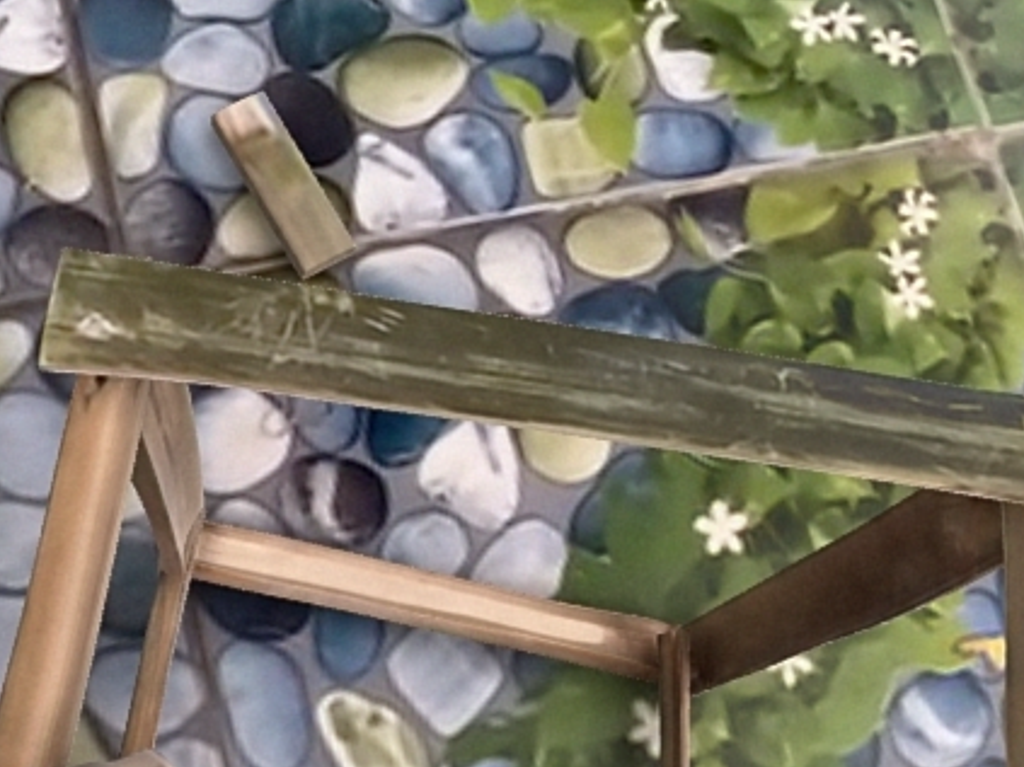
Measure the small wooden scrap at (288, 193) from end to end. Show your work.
Physical span ≈ 8.0 cm
Endpoints: (235, 103), (330, 265)
Apparent span = √((330 − 235)² + (265 − 103)²) = 188 px
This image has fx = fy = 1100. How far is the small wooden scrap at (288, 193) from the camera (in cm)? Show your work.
Distance from the camera = focal length × physical span ÷ apparent span = 1100 × 8.0 ÷ 188 = 46.8 cm
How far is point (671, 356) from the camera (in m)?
0.228
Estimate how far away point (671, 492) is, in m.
0.464
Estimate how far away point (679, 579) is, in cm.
45.6
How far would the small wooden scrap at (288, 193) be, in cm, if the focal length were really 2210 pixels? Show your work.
Distance from the camera = focal length × physical span ÷ apparent span = 2210 × 8.0 ÷ 188 = 94.0 cm
